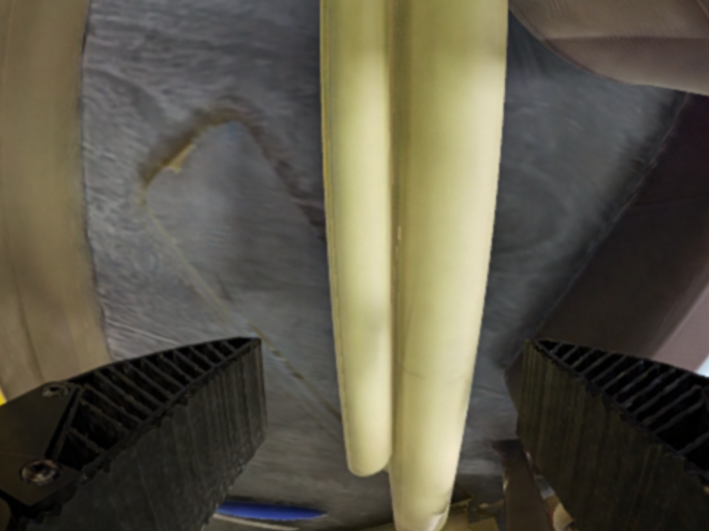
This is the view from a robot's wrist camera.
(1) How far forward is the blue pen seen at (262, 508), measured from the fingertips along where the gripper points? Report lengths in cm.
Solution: Around 7.8 cm to go.
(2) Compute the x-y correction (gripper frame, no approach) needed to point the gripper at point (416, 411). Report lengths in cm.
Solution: It's 0.7 cm right and 2.0 cm down.
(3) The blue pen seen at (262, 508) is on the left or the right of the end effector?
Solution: Left, that's it.
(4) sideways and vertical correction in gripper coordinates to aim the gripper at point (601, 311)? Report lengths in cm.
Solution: You'd move 6.7 cm right and 1.2 cm up.
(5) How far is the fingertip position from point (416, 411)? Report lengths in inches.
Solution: It's 1.3 in.
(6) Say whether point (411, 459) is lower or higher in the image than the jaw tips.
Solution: Point (411, 459) is lower in the image.
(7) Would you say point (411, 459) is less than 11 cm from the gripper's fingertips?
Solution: yes
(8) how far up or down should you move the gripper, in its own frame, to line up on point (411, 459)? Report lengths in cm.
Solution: You'd move 4.6 cm down.
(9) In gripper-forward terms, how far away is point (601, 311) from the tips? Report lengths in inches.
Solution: Something like 0.9 in.
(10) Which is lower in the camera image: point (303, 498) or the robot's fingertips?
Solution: Point (303, 498) is lower in the camera image.
